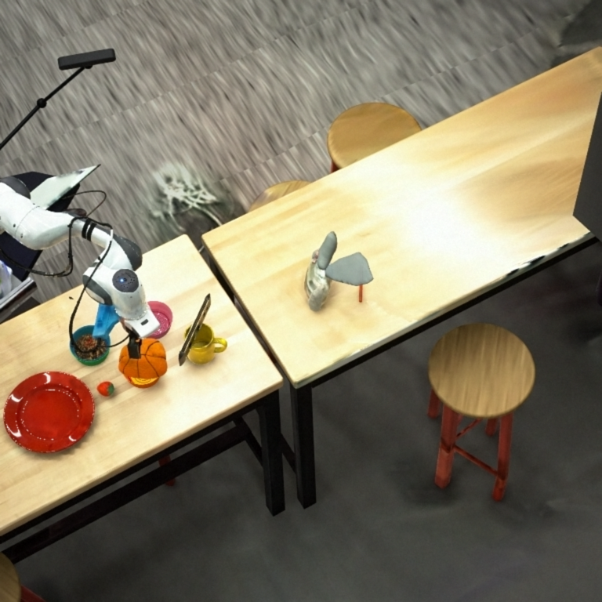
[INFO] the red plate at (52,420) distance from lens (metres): 4.17
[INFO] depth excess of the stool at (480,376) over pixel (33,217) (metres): 0.69
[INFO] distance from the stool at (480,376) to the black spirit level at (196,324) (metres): 0.97
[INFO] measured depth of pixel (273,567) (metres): 4.95
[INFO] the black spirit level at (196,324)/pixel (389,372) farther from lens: pixel (389,372)
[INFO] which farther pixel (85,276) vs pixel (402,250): pixel (402,250)
